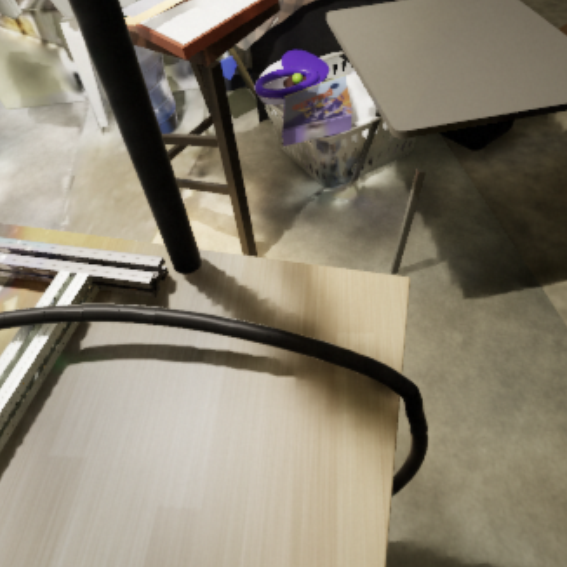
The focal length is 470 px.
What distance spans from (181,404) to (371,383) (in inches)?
7.23

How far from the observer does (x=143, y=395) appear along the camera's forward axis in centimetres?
47.4

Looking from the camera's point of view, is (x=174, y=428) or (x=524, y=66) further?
(x=524, y=66)

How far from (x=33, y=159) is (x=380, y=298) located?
203.5cm

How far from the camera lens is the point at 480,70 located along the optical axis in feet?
3.393

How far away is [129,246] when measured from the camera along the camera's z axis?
600mm

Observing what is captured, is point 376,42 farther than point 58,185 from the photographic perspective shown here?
No

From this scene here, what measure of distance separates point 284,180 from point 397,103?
901mm

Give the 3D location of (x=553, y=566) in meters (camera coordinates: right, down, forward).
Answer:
(0.565, 0.588, 1.029)

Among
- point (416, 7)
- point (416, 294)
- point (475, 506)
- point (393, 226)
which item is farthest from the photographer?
point (393, 226)

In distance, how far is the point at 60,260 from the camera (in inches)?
21.98

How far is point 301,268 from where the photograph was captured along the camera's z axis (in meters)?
0.556

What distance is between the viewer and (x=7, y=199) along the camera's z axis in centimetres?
190.4

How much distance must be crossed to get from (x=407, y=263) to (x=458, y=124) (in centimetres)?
66.9

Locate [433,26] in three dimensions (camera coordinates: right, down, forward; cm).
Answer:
(39.1, -66.6, 118.0)

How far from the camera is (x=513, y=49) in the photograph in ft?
3.542

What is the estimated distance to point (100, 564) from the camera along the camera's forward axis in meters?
0.390

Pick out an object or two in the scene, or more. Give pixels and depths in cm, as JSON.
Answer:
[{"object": "toy", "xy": [300, 77], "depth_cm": 165.7}, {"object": "stool", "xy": [209, 68], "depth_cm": 105.8}, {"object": "laundry basket", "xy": [279, 110], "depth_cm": 167.4}, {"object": "puzzle box", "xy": [310, 113], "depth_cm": 151.2}]
